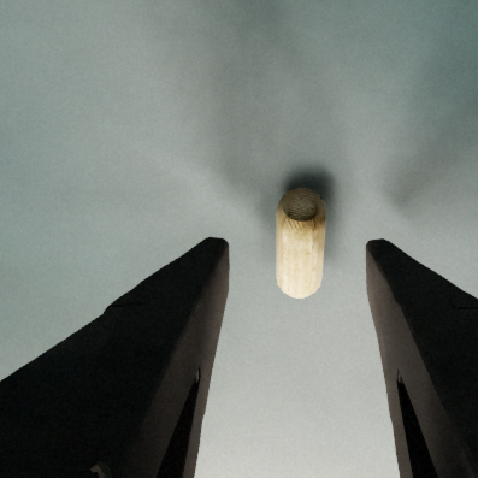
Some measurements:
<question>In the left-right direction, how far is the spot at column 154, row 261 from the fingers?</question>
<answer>26 mm to the left.</answer>
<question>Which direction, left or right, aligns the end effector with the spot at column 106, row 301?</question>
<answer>Left.</answer>
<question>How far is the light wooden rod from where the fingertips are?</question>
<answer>7 mm.</answer>
